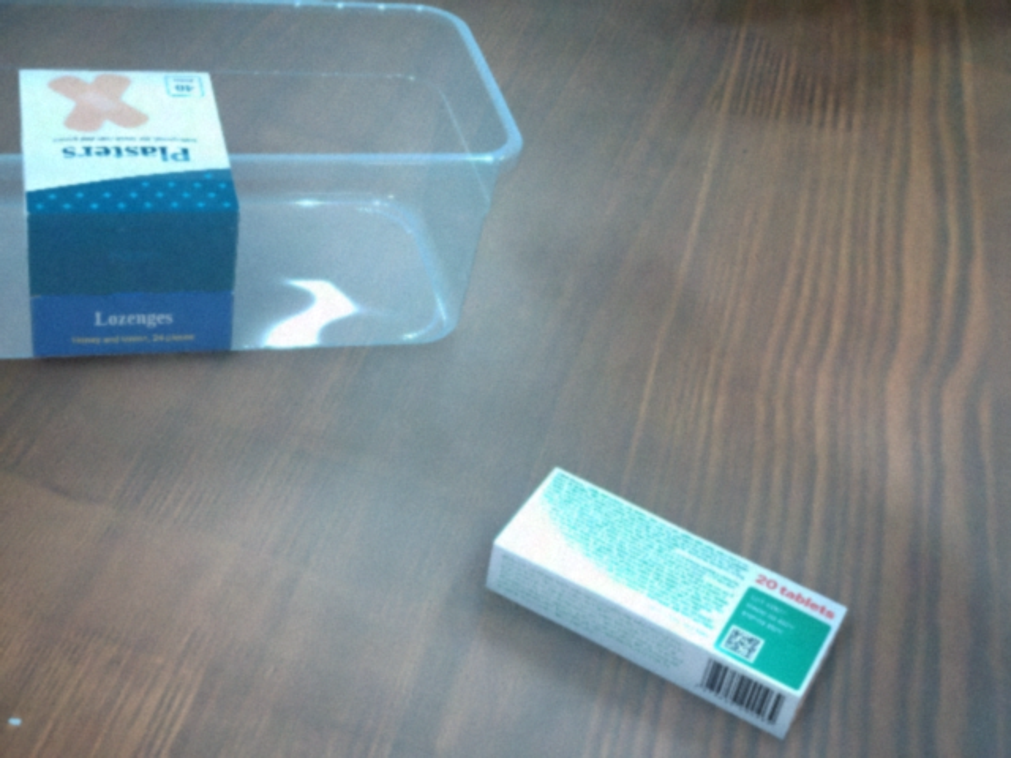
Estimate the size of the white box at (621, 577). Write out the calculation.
Real size: about 11.8 cm
Endpoints: (510, 522), (816, 674)
Size in the image = sqrt((816 - 510)^2 + (674 - 522)^2) = 342 px
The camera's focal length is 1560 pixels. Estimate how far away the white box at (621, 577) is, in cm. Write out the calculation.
Distance = focal length * real size / size in the image = 1560 * 11.8 / 342 = 53.8 cm
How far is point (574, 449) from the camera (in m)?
0.630
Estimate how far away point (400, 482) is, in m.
0.598
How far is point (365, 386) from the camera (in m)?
0.639
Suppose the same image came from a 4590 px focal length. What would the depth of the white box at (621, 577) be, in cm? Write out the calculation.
Distance = focal length * real size / size in the image = 4590 * 11.8 / 342 = 158.4 cm
